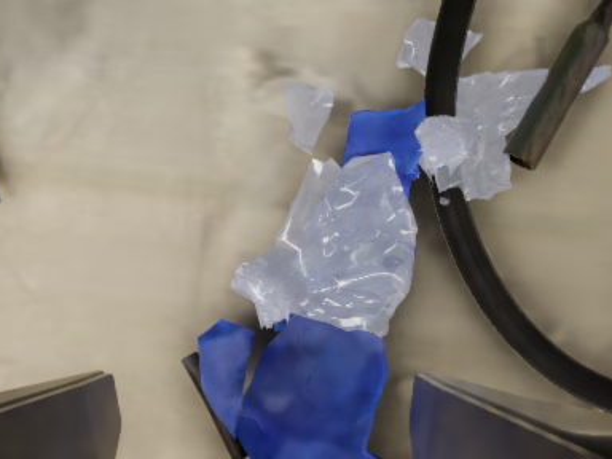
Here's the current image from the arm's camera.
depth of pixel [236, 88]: 160mm
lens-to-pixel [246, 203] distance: 159mm
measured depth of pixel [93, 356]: 157mm
